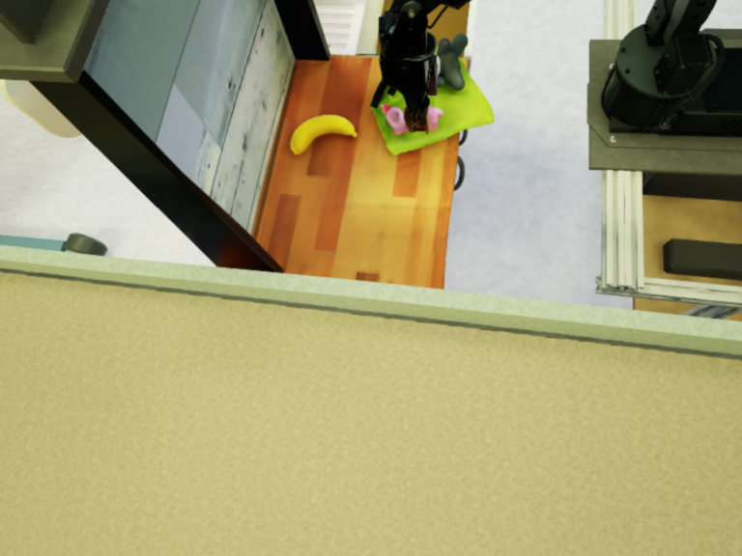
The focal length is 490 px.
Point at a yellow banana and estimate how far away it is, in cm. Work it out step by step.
Pixel: (330, 125)
Endpoints: (290, 140), (349, 122)
Apparent size = sqrt((349 - 290)**2 + (140 - 122)**2) = 62 px
True size ~ 8.1 cm
Distance from the camera = focal length * true size / apparent size = 490 * 8.1 / 62 = 64.0 cm
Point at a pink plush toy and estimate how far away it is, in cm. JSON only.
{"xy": [397, 117], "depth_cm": 61.1}
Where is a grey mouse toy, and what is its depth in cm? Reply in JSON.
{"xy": [453, 68], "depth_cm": 63.0}
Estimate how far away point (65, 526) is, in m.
0.396
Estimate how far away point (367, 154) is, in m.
0.645
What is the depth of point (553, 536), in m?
0.354
